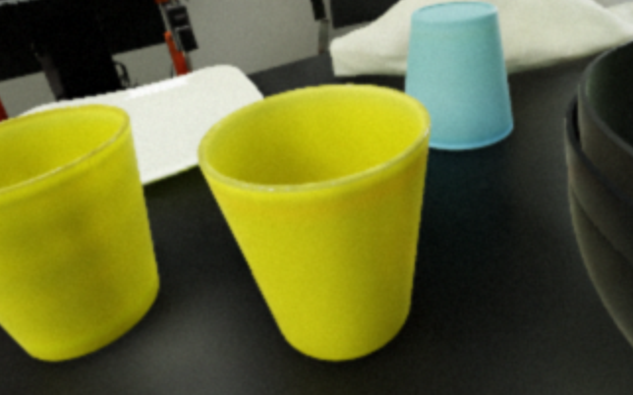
**Question:** Can you tell if the spot at x=624, y=228 is more than 20 cm away from the camera?
**Answer:** No.

**Question:** Of the yellow cup located at x=313, y=160 and the spot at x=527, y=18, which one is farther from the camera?
**Answer:** The spot at x=527, y=18.

**Question:** how far away is the spot at x=36, y=26 from the camera in this shot
(Unit: cm)
**Answer:** About 55.1 cm.

**Question:** Compare the depth of the spot at x=496, y=107 and the spot at x=295, y=152. Which is farther?
**Answer:** The spot at x=496, y=107.

**Question:** How far into the scene is the spot at x=91, y=111, counting from the camera in cm?
**Answer:** About 20.4 cm.

**Question:** What depth would a depth sensor at the camera report for the spot at x=24, y=342 in cm?
**Answer:** About 19.3 cm.

**Question:** Taking depth into account, what's the distance between the spot at x=24, y=342 and the yellow cup located at x=313, y=160 in cm?
**Answer:** About 13.0 cm.

